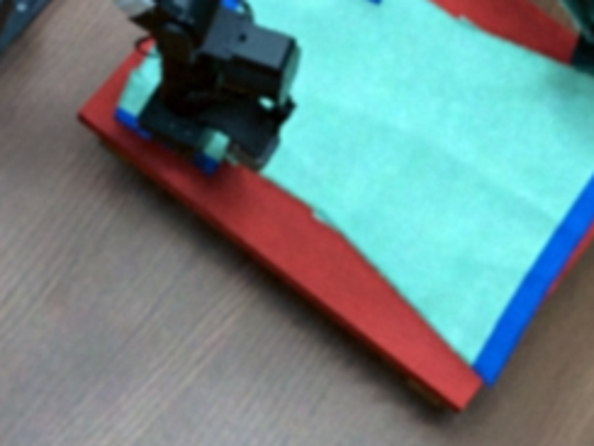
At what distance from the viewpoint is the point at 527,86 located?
2492 millimetres

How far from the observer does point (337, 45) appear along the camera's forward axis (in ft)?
8.11

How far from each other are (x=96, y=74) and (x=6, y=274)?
0.793 ft

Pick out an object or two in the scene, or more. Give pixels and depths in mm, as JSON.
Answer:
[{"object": "board", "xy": [363, 296], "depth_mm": 2382}, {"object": "shirt", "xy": [393, 130], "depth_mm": 2448}]

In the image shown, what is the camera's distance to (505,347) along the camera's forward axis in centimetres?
238.4

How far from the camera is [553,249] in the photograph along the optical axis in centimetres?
243.1

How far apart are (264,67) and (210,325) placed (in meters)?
0.37

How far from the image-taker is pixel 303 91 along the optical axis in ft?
8.02

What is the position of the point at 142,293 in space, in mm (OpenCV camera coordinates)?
(-156, 72, 2437)

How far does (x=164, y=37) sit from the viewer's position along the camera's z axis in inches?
84.32

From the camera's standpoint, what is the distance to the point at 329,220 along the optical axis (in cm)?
240.0

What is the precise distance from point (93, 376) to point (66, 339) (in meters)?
0.05

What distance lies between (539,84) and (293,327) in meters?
0.36

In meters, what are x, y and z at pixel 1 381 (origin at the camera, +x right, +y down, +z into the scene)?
(-0.292, 0.156, 2.379)

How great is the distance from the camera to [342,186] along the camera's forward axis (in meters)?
2.42
